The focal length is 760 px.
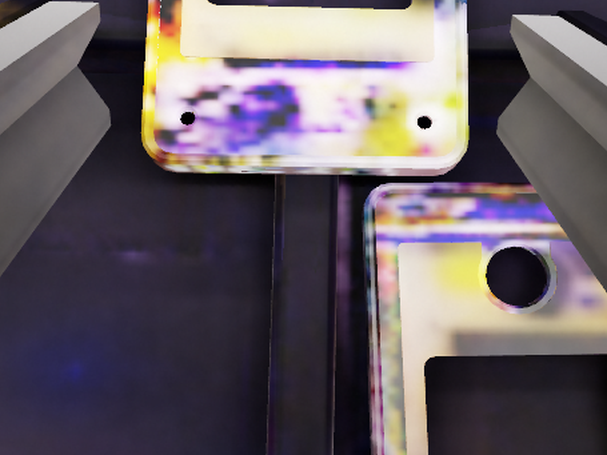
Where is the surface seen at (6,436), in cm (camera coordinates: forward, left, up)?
(13.4, 5.2, -3.7)

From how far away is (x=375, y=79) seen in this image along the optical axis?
0.13m

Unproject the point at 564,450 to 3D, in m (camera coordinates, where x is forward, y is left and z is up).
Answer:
(0.135, -0.047, -0.040)

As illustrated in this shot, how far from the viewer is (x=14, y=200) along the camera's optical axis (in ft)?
0.29

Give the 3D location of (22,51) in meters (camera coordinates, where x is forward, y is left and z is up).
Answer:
(0.090, 0.033, 0.021)

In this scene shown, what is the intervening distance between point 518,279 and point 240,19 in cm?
6.8

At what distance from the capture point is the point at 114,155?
0.14m

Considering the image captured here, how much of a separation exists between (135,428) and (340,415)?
1.43 inches

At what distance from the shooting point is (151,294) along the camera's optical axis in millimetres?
139

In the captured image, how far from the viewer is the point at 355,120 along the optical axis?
0.12 metres

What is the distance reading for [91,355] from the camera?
5.38 inches

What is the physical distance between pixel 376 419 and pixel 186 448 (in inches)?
1.34

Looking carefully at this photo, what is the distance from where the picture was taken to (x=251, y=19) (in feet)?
0.42

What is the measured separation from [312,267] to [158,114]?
0.04 m

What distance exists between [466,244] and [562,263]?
0.02m

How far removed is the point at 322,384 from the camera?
0.405 feet

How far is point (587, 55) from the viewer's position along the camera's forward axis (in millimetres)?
96

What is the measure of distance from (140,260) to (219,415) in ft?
0.10
